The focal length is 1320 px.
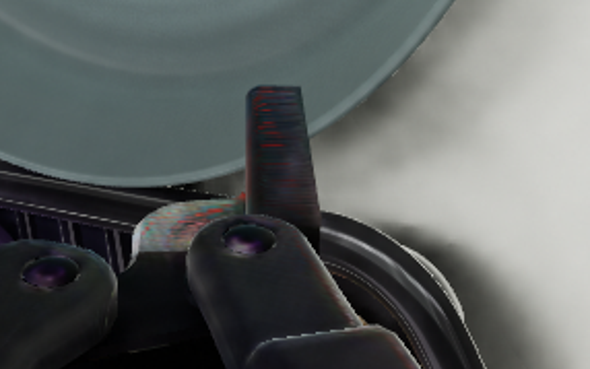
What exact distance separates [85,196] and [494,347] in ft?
0.334

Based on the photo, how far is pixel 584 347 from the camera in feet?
0.948

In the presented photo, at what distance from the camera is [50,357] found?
110mm

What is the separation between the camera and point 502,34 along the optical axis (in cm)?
27.2

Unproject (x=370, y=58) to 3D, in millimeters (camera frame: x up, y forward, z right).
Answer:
(24, 255, 14)

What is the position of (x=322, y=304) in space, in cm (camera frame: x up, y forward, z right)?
(-1.0, 11.4, 0.2)

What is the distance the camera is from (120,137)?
1.005 ft

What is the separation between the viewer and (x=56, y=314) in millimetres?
112

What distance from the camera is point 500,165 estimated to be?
284mm

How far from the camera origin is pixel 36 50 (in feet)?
1.097

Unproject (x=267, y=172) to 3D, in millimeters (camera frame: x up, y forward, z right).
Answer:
(1, 142, -3)

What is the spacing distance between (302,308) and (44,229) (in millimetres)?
269

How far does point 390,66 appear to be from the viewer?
244mm

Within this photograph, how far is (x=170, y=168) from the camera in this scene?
11.35 inches
